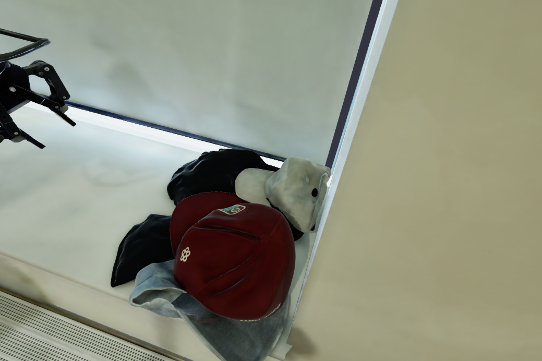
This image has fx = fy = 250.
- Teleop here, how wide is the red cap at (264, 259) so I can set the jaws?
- 0.190 m.
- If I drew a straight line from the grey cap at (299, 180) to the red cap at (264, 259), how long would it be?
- 0.221 m.
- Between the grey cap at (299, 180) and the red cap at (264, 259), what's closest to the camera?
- The red cap.
